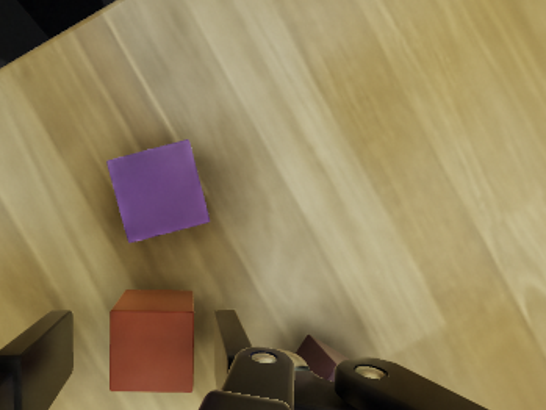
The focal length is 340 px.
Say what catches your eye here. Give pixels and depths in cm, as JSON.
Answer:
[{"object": "red cube", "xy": [166, 351], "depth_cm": 9.5}, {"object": "purple cube", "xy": [143, 187], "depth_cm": 9.4}]

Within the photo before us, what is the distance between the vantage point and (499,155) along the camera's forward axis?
15.2 centimetres

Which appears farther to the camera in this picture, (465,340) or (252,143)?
(465,340)

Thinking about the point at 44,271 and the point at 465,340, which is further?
the point at 465,340

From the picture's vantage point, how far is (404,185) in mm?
143

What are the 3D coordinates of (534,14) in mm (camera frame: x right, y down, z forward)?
(87, -67, 154)

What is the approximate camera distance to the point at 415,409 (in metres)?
0.056

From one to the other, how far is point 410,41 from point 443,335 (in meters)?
0.109

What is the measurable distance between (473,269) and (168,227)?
0.116 meters

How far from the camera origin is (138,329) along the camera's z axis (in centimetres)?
9.3

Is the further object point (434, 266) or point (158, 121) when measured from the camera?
point (434, 266)

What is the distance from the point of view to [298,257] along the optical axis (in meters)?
0.133

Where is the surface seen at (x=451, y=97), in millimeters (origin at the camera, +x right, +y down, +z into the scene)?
(60, -38, 147)

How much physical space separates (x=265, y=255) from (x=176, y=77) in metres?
0.073

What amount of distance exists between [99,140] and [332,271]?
9.9 centimetres

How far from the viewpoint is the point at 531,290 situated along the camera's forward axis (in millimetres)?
155

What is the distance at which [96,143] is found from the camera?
0.113 metres

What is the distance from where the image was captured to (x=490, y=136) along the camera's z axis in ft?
0.494
